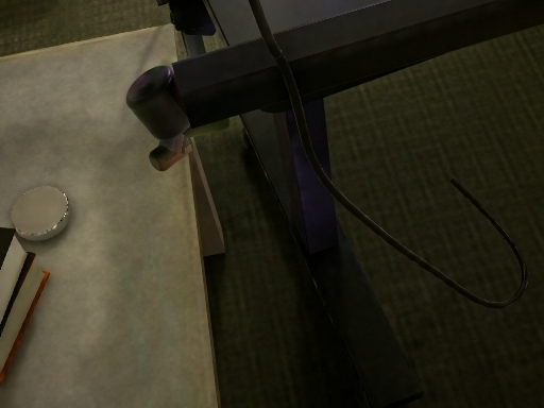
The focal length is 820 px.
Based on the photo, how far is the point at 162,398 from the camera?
74.3cm

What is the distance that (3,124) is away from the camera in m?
0.969

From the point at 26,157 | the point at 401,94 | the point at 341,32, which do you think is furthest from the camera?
the point at 401,94

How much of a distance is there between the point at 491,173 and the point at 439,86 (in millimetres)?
219

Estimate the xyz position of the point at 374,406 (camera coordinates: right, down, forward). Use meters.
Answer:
(0.139, 0.274, 1.103)

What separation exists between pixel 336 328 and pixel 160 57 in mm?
463

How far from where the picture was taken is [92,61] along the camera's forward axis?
3.326ft

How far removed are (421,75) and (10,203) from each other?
0.886m

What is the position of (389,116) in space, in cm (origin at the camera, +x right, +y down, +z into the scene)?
(21.4, -16.0, 148.5)

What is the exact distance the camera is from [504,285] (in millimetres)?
1261

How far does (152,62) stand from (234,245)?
0.446 m

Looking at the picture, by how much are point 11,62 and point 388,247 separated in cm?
64.7

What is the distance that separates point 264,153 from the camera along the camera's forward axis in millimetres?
1381

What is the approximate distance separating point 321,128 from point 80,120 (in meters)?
0.296

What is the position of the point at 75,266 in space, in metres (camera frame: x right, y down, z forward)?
(-0.202, 0.064, 0.839)

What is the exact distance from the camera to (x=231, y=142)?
1.495 metres

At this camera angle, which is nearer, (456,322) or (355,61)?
(355,61)

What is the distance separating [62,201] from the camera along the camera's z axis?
34.40 inches

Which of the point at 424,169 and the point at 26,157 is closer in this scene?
the point at 26,157

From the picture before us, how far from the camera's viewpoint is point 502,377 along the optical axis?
1176 millimetres

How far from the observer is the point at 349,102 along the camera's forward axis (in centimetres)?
151.6

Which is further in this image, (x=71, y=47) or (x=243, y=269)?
(x=243, y=269)

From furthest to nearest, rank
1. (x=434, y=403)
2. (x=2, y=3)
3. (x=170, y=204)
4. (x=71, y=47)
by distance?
(x=2, y=3)
(x=434, y=403)
(x=71, y=47)
(x=170, y=204)
